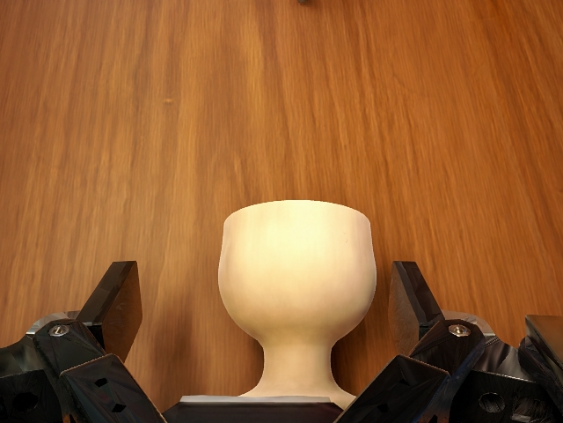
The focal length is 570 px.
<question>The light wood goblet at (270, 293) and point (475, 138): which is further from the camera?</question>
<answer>It would be point (475, 138).</answer>
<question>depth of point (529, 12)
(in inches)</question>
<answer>Somewhere near 10 in.</answer>
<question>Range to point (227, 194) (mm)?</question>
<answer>Close to 216 mm.</answer>
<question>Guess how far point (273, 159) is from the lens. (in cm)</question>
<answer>Looks like 22 cm.</answer>
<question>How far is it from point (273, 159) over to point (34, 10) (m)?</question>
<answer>They're about 0.14 m apart.</answer>
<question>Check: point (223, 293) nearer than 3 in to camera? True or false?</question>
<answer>False</answer>
